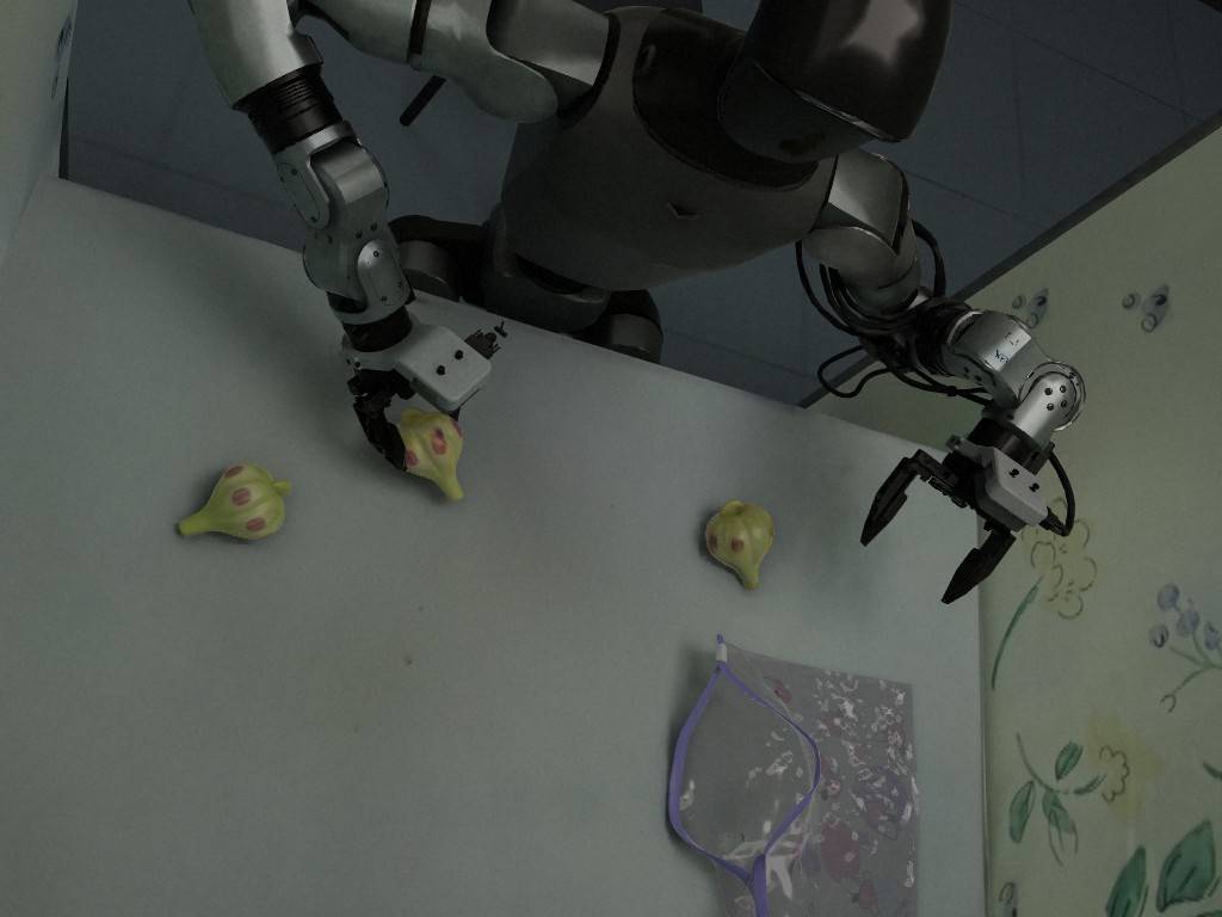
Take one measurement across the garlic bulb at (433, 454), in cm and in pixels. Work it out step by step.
True size: about 4.6 cm
Endpoints: (405, 454), (459, 454)
Apparent size = 459 - 405 = 54 px
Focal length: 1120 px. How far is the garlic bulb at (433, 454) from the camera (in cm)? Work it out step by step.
Depth = focal length * true size / apparent size = 1120 * 4.6 / 54 = 95.4 cm
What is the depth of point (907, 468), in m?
0.891
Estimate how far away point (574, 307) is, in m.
1.109
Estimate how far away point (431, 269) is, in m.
1.088
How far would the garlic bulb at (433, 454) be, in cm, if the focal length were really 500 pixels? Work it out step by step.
Depth = focal length * true size / apparent size = 500 * 4.6 / 54 = 42.6 cm
